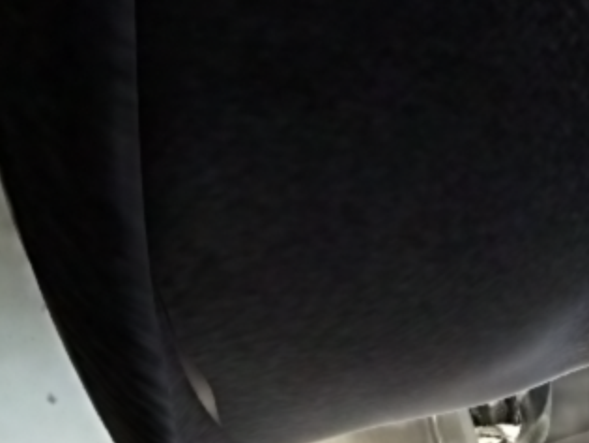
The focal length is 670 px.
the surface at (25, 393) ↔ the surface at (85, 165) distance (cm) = 19.8
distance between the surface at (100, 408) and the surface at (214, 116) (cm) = 4.3
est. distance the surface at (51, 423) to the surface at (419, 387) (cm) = 17.1
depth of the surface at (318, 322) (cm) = 9.9
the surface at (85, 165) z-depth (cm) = 6.5
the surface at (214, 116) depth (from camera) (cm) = 7.5
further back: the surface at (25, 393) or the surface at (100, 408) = surface at (25, 393)
